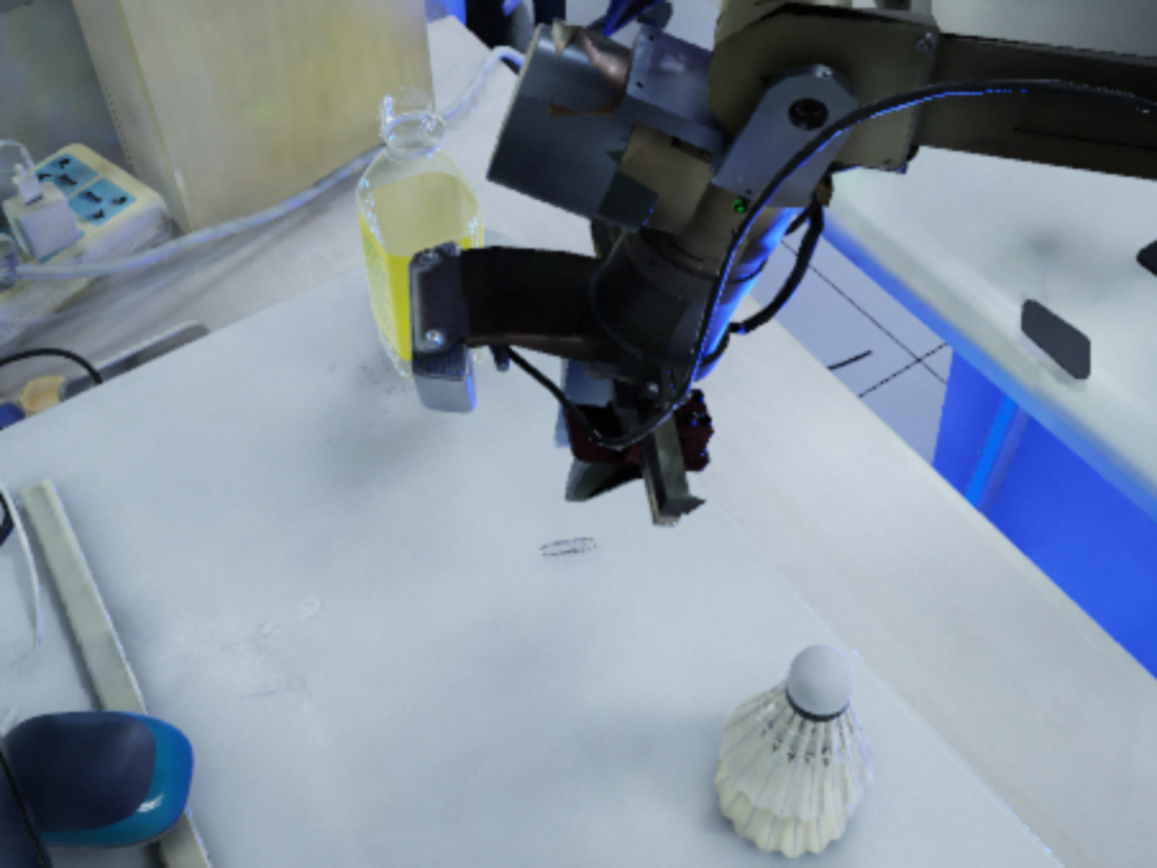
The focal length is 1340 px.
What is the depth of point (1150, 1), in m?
0.42
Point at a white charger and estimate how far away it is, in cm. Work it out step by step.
Location: (42, 221)
Edge pixels: (15, 232), (71, 207)
Apparent span = √((71 - 15)² + (232 - 207)²) = 61 px
Real span ≈ 3.6 cm
Distance from the camera = focal length · real span / apparent span = 1340 · 3.6 / 61 = 79.1 cm
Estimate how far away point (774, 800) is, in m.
0.55
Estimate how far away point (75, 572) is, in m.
0.65
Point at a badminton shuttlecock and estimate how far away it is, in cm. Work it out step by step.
Location: (774, 779)
Edge pixels: (719, 755), (859, 722)
Apparent span = √((859 - 719)² + (755 - 722)²) = 144 px
Real span ≈ 6.2 cm
Distance from the camera = focal length · real span / apparent span = 1340 · 6.2 / 144 = 57.7 cm
